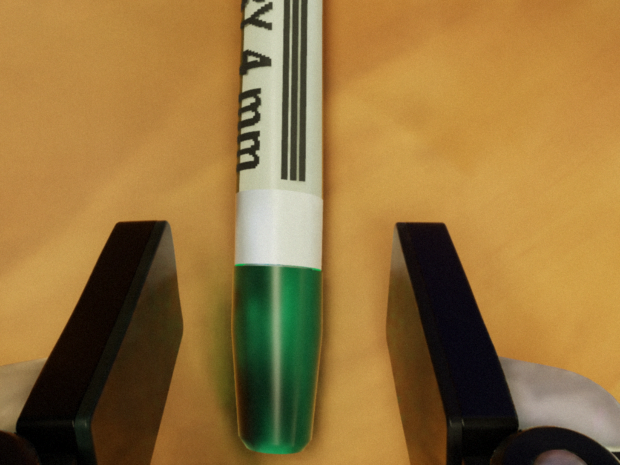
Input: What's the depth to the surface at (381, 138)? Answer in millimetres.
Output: I'd say 142 mm.
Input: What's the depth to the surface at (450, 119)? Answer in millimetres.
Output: I'd say 145 mm.
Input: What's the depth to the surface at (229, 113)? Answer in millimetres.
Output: I'd say 138 mm.
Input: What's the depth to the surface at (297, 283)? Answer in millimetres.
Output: I'd say 118 mm.
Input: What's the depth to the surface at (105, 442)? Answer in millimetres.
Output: I'd say 63 mm.
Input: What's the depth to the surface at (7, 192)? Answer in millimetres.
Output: I'd say 130 mm.
